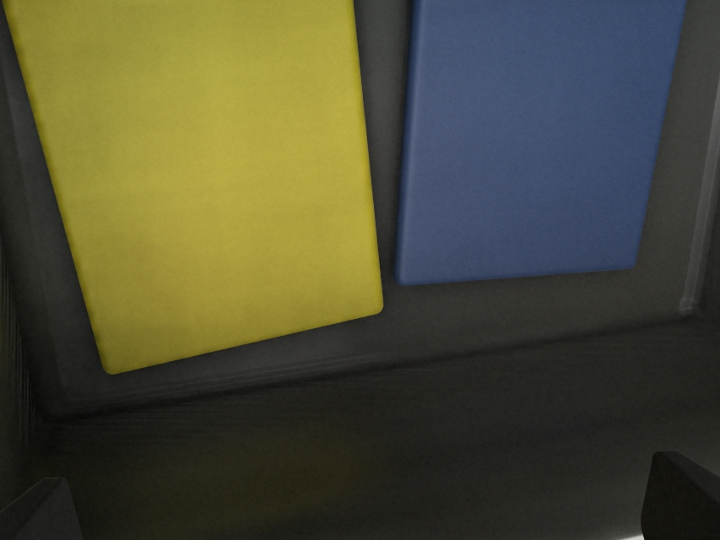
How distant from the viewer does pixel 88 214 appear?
0.568ft

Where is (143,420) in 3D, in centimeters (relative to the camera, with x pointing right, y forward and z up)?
(-5.3, 19.6, -3.7)

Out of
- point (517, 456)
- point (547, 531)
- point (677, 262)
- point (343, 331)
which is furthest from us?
point (677, 262)

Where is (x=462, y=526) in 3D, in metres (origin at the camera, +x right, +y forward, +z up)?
(0.021, 0.166, -0.053)

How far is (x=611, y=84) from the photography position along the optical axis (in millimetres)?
197

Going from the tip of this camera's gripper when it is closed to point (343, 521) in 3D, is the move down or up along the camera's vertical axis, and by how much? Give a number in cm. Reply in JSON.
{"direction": "down", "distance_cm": 2.1}

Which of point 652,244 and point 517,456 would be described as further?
point 652,244

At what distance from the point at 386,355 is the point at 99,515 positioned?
8.3 cm

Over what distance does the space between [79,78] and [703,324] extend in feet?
0.597

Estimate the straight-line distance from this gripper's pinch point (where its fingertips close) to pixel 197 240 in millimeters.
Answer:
89

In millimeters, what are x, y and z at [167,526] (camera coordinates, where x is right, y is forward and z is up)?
(-39, 165, -53)

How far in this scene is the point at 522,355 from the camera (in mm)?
224

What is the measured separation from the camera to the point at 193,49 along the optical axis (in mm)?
166

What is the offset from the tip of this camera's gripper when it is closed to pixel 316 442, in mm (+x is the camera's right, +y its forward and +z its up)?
(-11, 79, -9)

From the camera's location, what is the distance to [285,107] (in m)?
0.176

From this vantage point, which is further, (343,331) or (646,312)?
(646,312)

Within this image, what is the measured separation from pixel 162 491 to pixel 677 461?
11.2 centimetres

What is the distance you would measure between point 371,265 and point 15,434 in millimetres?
88

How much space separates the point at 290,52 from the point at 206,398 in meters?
0.089

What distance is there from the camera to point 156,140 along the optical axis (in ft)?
0.562

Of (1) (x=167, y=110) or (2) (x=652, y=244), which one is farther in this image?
(2) (x=652, y=244)

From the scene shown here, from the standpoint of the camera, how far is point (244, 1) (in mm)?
166

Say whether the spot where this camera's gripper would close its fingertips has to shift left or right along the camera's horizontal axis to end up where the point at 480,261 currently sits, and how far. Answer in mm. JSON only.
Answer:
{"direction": "right", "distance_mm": 30}

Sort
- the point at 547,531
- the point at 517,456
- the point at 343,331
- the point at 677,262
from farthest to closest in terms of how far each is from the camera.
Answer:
the point at 677,262
the point at 343,331
the point at 517,456
the point at 547,531

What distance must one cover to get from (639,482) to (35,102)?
15.1 cm

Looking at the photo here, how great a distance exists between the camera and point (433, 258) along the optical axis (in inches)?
7.94

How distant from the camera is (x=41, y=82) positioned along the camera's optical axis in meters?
0.160
